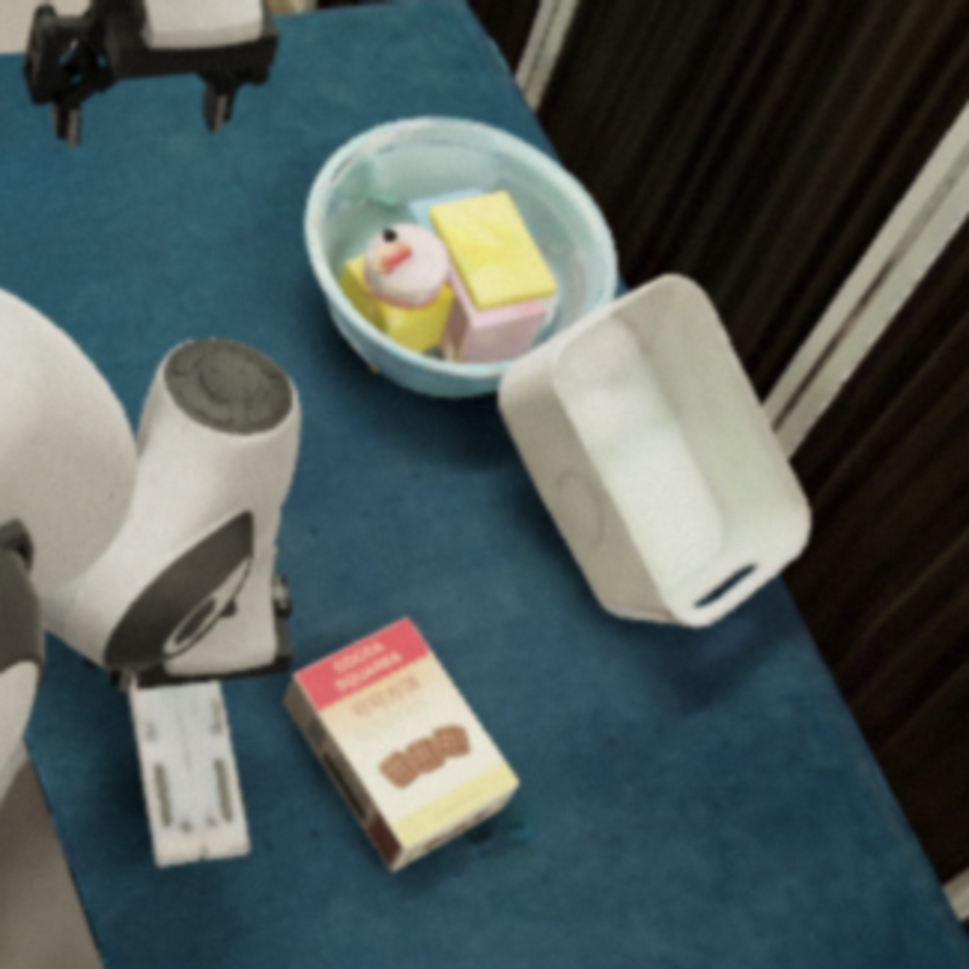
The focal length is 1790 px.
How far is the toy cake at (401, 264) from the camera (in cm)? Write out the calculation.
Actual span ≈ 6.7 cm
Edge pixels: (367, 247), (443, 286)
Apparent span = √((443 - 367)² + (286 - 247)²) = 85 px
Depth = focal length × actual span / apparent span = 1790 × 6.7 / 85 = 141.1 cm
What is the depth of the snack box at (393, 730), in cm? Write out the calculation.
Actual span ≈ 15.5 cm
Edge pixels: (342, 650), (459, 833)
Apparent span = √((459 - 342)² + (833 - 650)²) = 217 px
Depth = focal length × actual span / apparent span = 1790 × 15.5 / 217 = 127.9 cm
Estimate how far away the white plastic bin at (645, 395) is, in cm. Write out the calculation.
Actual span ≈ 25.1 cm
Edge pixels: (584, 316), (730, 608)
Apparent span = √((730 - 584)² + (608 - 316)²) = 326 px
Depth = focal length × actual span / apparent span = 1790 × 25.1 / 326 = 137.8 cm
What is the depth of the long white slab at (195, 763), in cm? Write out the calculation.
Actual span ≈ 5.8 cm
Edge pixels: (143, 772), (231, 757)
Apparent span = √((231 - 143)² + (772 - 757)²) = 89 px
Depth = focal length × actual span / apparent span = 1790 × 5.8 / 89 = 116.7 cm
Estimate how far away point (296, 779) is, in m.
1.28
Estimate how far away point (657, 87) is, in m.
1.71
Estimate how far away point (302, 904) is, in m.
1.24
